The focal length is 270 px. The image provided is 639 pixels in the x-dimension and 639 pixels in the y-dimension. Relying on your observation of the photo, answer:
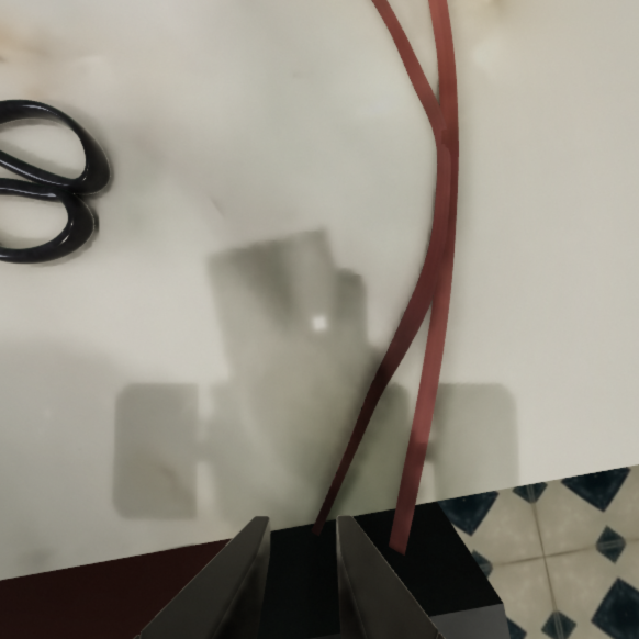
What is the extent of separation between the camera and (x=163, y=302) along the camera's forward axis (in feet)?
0.456

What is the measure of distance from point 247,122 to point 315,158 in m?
0.042

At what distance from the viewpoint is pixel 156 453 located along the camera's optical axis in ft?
0.452

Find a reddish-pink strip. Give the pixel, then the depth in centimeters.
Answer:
(408, 489), 13.3 centimeters

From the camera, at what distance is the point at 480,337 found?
0.138 metres

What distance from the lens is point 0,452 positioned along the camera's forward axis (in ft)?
0.454

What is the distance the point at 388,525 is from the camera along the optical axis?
0.200 meters

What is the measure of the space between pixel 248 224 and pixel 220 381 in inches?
3.29

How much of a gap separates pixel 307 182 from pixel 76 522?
21.1 centimetres

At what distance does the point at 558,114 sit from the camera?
0.458 ft

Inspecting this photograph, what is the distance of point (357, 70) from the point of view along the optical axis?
141 millimetres

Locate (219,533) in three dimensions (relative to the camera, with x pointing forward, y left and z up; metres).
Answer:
(0.137, 0.051, -0.107)

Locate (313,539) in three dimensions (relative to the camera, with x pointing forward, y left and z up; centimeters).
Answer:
(19.9, 0.5, -16.1)

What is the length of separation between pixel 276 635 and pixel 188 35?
0.323m

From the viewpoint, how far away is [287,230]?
13.9 cm

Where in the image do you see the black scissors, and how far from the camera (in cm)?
(7,112), 13.3 cm
